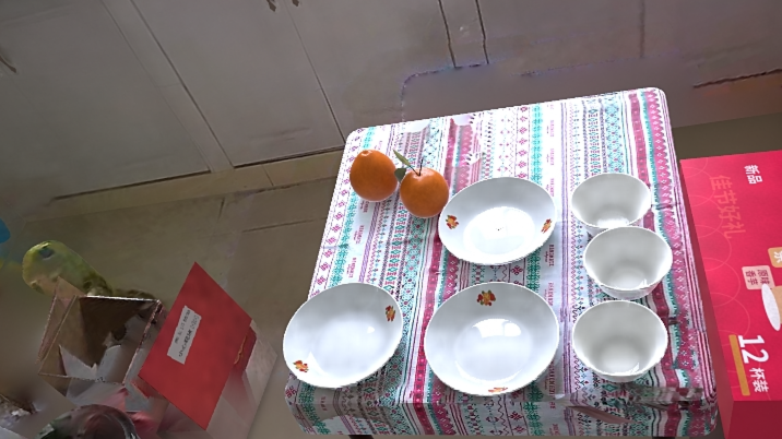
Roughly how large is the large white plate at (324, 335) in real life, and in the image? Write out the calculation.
True size ≈ 17.8 cm
Edges: (286, 363), (399, 307)
Apparent size = √((399 − 286)² + (363 − 307)²) = 126 px
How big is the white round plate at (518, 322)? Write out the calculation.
True size ≈ 17.7 cm
Edges: (423, 339), (558, 339)
Apparent size = 558 − 423 = 135 px
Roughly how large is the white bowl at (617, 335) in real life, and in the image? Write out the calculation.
True size ≈ 10.9 cm
Edges: (588, 307), (649, 368)
Apparent size = √((649 − 588)² + (368 − 307)²) = 86 px
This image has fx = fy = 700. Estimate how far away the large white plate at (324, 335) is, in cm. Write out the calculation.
Depth = focal length × true size / apparent size = 700 × 17.8 / 126 = 98.9 cm
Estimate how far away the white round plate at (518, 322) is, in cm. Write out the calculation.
Depth = focal length × true size / apparent size = 700 × 17.7 / 135 = 91.8 cm
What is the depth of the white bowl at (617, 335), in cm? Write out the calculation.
Depth = focal length × true size / apparent size = 700 × 10.9 / 86 = 88.7 cm
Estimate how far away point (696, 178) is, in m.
1.043
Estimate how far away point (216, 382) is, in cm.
151.4
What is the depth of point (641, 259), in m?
0.952
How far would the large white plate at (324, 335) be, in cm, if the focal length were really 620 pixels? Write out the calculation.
Depth = focal length × true size / apparent size = 620 × 17.8 / 126 = 87.6 cm
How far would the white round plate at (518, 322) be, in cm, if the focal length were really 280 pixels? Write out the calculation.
Depth = focal length × true size / apparent size = 280 × 17.7 / 135 = 36.7 cm
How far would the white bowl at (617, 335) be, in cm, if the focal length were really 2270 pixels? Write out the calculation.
Depth = focal length × true size / apparent size = 2270 × 10.9 / 86 = 287.7 cm
